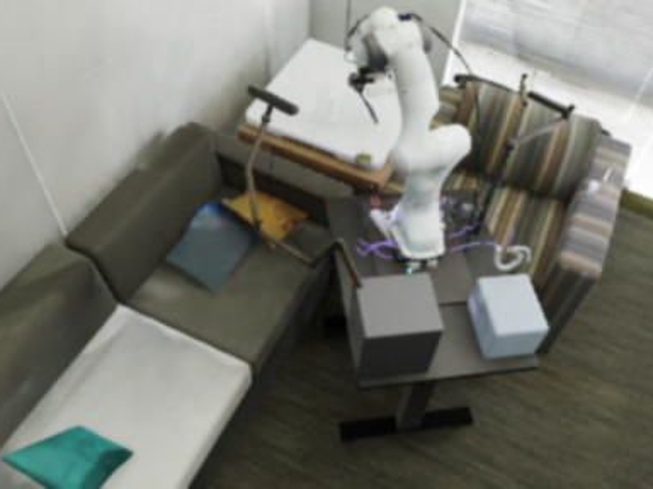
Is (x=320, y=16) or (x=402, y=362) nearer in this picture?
(x=402, y=362)

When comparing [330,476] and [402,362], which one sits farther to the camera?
[330,476]

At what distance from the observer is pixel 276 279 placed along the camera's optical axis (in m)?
2.366

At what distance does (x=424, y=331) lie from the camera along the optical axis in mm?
1641

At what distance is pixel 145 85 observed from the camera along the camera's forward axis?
225.9 cm

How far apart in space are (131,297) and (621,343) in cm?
208.1

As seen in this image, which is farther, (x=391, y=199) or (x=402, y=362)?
(x=391, y=199)

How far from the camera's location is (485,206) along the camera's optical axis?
6.851 ft

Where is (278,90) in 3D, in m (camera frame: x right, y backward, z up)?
(-0.201, -2.670, 0.643)

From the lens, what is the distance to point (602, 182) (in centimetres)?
252.2

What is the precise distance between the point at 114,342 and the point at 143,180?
0.562 meters

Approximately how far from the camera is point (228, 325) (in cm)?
224.0

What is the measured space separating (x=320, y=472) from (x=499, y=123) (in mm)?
1573

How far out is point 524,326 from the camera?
5.834 ft

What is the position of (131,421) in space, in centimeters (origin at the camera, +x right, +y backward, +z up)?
(-60.8, -202.3, -55.6)

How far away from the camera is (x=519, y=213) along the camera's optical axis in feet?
8.644

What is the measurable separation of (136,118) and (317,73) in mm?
835
